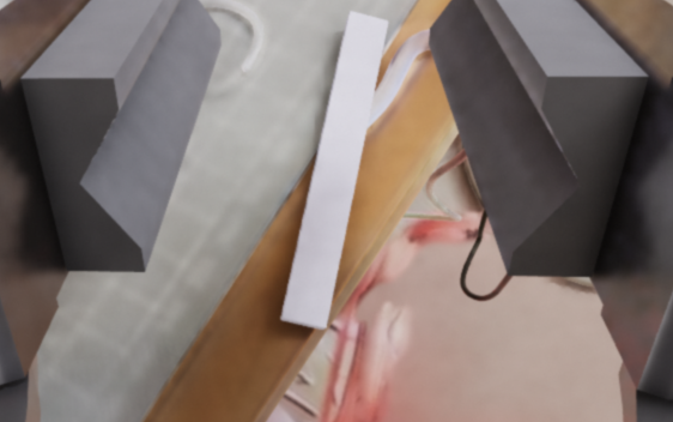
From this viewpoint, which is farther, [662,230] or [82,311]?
[82,311]

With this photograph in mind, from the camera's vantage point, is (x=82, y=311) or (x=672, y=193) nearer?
(x=672, y=193)

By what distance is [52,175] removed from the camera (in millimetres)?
60

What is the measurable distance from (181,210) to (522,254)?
8.9cm

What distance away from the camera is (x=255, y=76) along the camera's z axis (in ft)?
0.50

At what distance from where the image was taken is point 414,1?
16.0 centimetres

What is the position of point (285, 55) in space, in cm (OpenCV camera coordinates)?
(-1.1, -3.3, 15.4)

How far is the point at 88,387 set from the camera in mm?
127

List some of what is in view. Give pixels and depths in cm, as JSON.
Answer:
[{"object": "small white strip", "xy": [350, 95], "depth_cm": 14.6}]

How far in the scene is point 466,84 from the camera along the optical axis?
0.09m

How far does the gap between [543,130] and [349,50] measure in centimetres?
8.3

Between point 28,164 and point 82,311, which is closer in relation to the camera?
point 28,164

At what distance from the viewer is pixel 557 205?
0.208ft

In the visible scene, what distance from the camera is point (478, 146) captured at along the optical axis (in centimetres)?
8.2

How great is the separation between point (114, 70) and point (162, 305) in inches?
3.26

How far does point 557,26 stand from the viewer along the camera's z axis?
66 millimetres

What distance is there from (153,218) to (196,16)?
1.96 inches

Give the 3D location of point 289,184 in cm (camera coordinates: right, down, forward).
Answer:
(-1.0, -0.5, 14.3)
